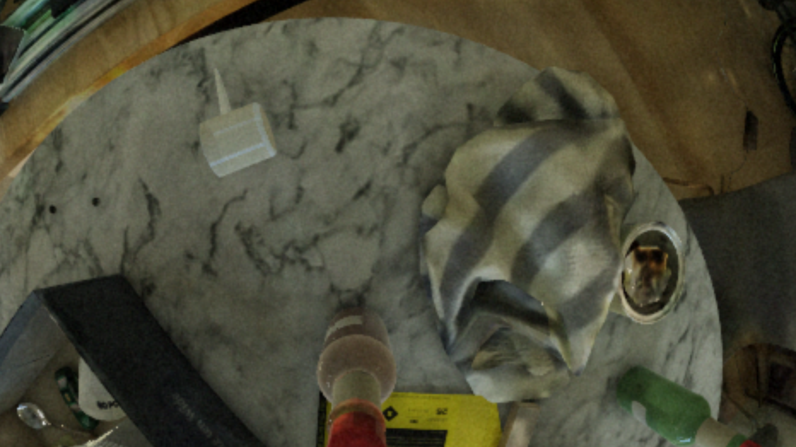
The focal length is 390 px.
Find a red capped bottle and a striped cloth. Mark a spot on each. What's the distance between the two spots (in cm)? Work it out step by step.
Red capped bottle: at (352, 342), depth ≈ 22.0 cm
Striped cloth: at (508, 207), depth ≈ 24.8 cm
Gap across the image ≈ 13.1 cm
Depth gap = 24.8 − 22.0 = 2.8 cm
Straight-line distance = √(gap across the image² + depth gap²) = √(13.1² + 2.8²) = 13.4 cm
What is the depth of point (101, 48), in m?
0.331
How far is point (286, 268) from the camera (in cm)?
31.5
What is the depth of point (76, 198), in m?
0.312
